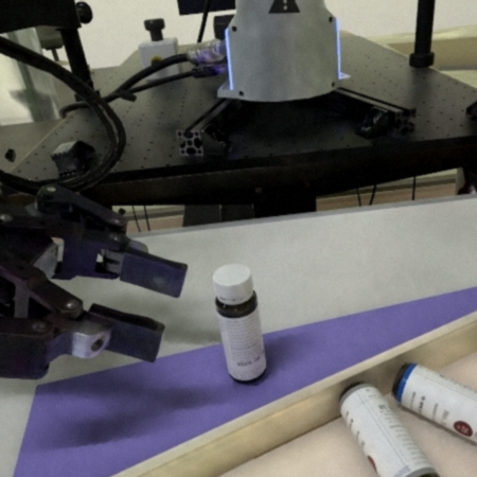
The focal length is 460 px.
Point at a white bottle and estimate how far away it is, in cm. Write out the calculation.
Pixel: (433, 399)
Edges: (449, 429), (470, 387)
Span in pixels = √((470 - 449)² + (429 - 387)²) = 47 px
Real span ≈ 2.4 cm
Depth = focal length × real span / span in pixels = 460 × 2.4 / 47 = 23.5 cm
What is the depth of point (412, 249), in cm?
39.8
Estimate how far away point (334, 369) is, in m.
0.291
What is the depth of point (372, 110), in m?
0.563
